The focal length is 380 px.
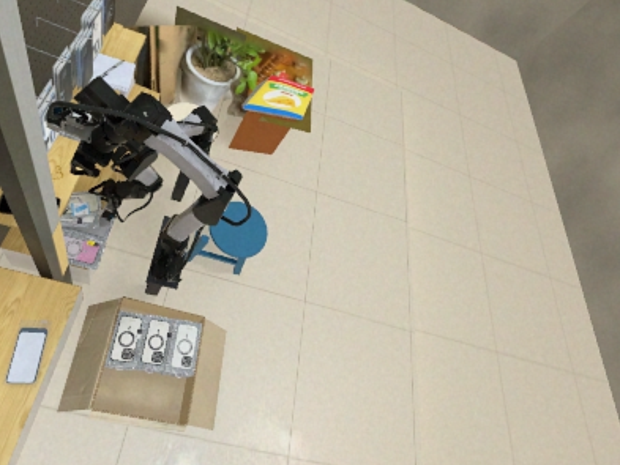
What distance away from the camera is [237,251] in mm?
1556

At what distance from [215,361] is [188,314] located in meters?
0.218

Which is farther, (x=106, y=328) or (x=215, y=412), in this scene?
(x=215, y=412)

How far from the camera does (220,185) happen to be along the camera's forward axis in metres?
0.761

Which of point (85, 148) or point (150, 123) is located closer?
point (150, 123)

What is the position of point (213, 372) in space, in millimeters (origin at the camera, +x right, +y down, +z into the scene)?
(-372, 542, 1449)

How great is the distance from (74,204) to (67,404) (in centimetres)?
68.2

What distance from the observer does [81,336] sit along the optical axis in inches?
51.52

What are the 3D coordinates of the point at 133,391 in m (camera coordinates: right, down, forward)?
(-0.653, 0.591, 1.358)

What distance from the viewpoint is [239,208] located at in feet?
5.366

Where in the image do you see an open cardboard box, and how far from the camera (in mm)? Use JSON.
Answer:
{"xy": [109, 396], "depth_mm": 1315}

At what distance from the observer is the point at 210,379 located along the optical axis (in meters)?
1.426

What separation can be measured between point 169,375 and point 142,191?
72.3 centimetres

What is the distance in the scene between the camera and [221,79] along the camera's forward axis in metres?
1.817

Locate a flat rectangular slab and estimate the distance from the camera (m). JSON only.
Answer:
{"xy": [19, 360], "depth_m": 1.062}

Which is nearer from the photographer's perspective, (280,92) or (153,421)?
(153,421)

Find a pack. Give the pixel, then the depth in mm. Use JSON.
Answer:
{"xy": [185, 352], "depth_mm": 1359}

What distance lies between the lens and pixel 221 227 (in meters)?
1.560

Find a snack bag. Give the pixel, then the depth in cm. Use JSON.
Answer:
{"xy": [276, 93], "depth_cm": 178.5}

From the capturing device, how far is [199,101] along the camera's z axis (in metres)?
1.861

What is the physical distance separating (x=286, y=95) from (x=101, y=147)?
1220 millimetres
